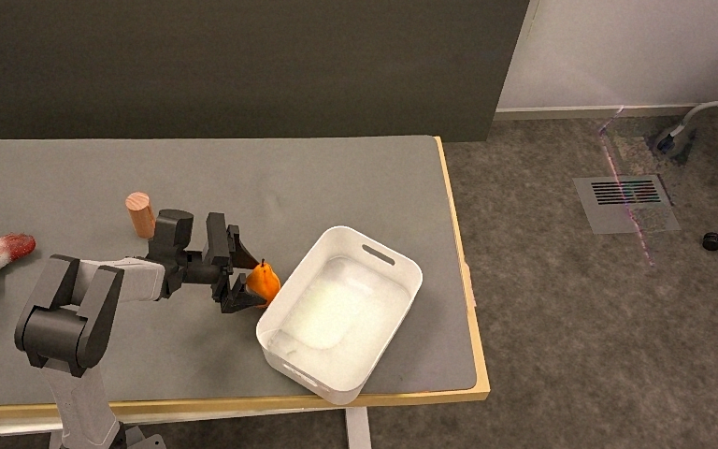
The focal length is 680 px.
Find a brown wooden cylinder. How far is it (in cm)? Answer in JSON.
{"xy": [142, 222], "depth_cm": 132.2}
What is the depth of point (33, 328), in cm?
80.7
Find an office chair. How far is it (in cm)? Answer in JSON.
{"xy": [666, 149], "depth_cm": 262.1}
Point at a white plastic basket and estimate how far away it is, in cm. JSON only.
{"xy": [326, 349], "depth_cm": 124.8}
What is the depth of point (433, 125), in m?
2.54
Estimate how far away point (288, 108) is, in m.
2.39
